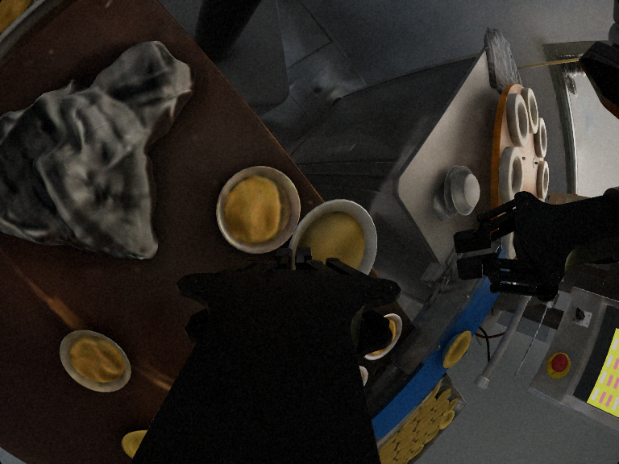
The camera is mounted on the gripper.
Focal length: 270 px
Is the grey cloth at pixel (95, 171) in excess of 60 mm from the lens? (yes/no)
yes
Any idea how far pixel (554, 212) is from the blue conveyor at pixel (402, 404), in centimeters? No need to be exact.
39
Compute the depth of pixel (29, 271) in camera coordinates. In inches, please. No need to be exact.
5
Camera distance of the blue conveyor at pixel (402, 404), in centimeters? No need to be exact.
37
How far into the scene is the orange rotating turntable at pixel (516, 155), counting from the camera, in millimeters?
344
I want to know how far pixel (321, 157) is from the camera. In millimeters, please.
681
